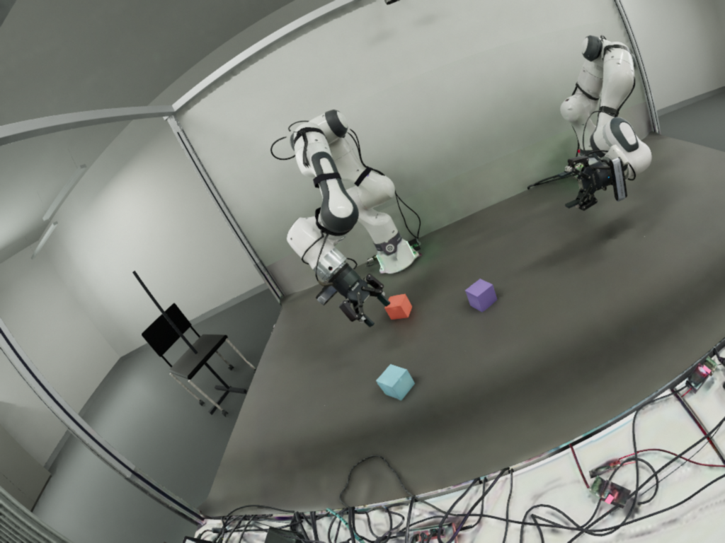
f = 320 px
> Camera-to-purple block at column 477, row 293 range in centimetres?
87.2
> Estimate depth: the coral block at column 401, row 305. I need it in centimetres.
102.6
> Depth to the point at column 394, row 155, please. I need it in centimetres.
138.4
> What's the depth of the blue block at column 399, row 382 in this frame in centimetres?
74.7
